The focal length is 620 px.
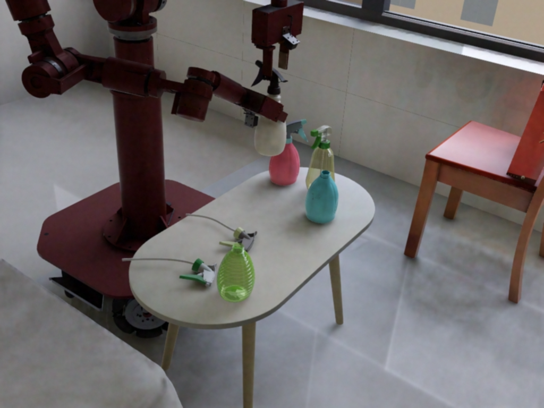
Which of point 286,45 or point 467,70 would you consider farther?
point 467,70

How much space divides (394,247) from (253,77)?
3.976 feet

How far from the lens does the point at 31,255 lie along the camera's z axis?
7.059 ft

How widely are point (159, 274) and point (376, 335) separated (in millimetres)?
775

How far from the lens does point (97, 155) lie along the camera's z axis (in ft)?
9.196

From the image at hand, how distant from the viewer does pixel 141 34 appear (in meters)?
1.537

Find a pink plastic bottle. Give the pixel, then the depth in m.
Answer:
(281,162), 1.797 m

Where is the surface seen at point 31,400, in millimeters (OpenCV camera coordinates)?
(-425, 348, 1096)

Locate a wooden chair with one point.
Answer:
(485, 172)

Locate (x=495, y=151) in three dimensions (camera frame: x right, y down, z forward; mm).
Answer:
(752, -176, 2088)

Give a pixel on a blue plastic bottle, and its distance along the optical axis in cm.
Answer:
(327,206), 164.0 cm

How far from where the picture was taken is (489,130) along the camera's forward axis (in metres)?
2.232

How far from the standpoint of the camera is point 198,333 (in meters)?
1.867

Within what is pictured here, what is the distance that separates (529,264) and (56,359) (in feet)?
5.667

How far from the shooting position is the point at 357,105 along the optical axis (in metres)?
2.746

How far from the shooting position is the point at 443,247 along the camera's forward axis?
2.326 metres

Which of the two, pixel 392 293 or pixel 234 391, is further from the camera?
pixel 392 293

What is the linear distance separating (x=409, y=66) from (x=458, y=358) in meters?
1.223

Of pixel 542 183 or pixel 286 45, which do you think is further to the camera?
pixel 542 183

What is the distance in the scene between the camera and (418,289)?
6.907 ft

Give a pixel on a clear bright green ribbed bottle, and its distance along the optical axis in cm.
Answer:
(242, 272), 133.7 cm
